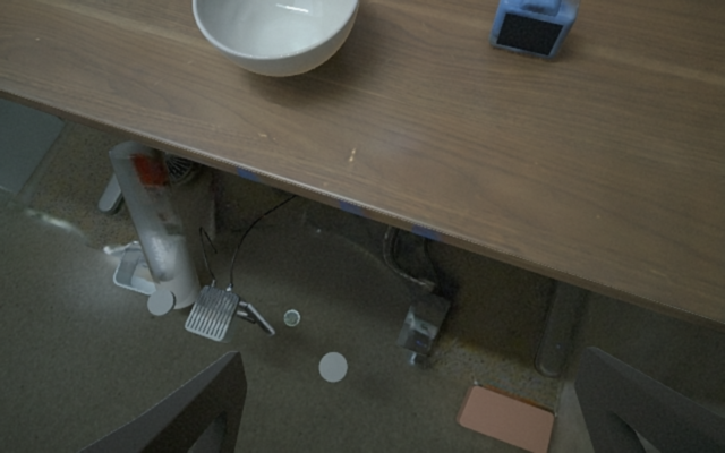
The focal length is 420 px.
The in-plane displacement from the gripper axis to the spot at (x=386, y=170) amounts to 0.1 inches left and 1.3 inches down.
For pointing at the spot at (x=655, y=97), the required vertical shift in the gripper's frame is up.
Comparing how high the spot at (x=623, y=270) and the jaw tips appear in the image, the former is higher.
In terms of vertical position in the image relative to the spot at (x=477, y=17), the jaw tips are further down.
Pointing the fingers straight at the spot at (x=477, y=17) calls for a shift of 3.4 inches right and 3.4 inches up.
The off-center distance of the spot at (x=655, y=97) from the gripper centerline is 9.3 inches right.
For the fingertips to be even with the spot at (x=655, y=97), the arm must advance 12.3 inches.
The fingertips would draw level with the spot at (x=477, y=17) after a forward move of 15.1 inches.
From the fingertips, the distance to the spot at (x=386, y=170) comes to 10.5 inches.
